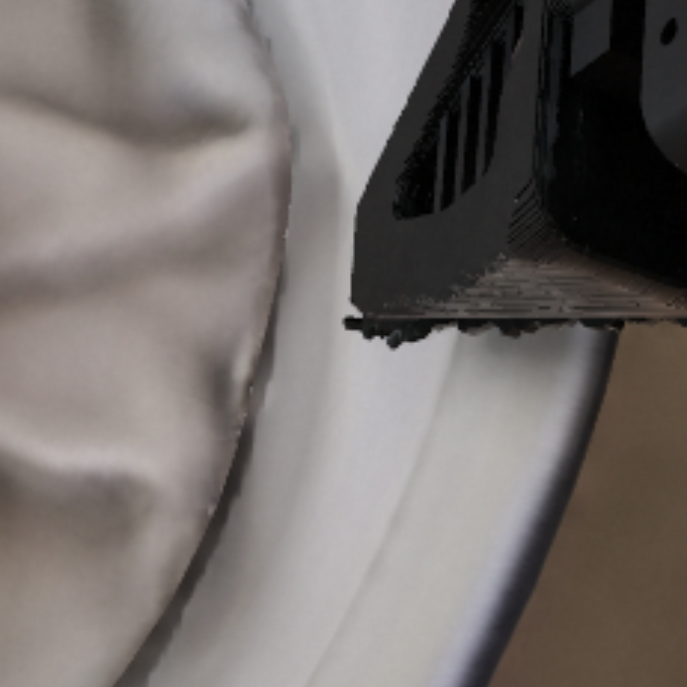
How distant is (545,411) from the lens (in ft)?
1.060

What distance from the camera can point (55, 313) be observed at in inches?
16.55

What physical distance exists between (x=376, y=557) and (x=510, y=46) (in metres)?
0.062

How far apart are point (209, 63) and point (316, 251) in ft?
0.117

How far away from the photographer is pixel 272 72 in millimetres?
428

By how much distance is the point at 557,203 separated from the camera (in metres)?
0.249

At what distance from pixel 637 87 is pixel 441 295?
0.046 metres

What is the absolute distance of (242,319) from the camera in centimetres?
41.6

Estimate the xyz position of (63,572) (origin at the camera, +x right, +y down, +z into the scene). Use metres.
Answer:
(-0.039, 0.032, 0.405)

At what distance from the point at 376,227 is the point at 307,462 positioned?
3.24 inches

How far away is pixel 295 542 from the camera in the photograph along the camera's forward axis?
0.382 m

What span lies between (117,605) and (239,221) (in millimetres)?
60

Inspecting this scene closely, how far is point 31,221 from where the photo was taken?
1.398ft

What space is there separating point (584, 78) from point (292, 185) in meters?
0.173

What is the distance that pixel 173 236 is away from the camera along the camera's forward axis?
0.423 m

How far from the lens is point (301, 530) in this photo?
38.2cm

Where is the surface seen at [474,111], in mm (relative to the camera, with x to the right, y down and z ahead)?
(14, -24, 304)

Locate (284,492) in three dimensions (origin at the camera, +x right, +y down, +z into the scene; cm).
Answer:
(-0.8, 2.1, 40.0)
